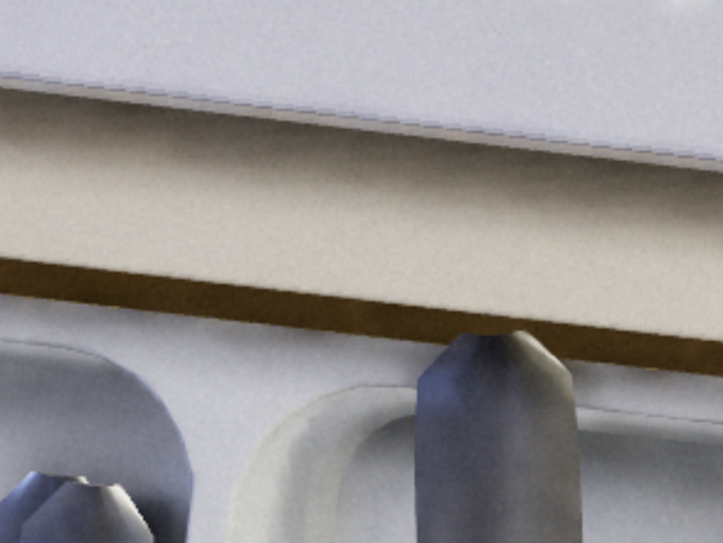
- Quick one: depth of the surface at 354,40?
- The distance from the camera to the surface at 354,40 is 18.1 centimetres.
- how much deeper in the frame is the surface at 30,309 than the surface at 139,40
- The distance from the camera to the surface at 30,309 minus the distance to the surface at 139,40 comes out to 5.8 centimetres.
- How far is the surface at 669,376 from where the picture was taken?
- The distance from the camera to the surface at 669,376 is 23.4 centimetres.
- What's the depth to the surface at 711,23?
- The range from the camera to the surface at 711,23 is 17.8 centimetres.
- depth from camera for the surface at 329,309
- Measured from the camera, the surface at 329,309 is 29.0 centimetres away.
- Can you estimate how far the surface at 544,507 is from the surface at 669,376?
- The straight-line distance between the surface at 669,376 and the surface at 544,507 is 1.9 centimetres.
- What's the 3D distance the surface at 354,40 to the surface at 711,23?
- The Euclidean distance from the surface at 354,40 to the surface at 711,23 measures 2.8 centimetres.
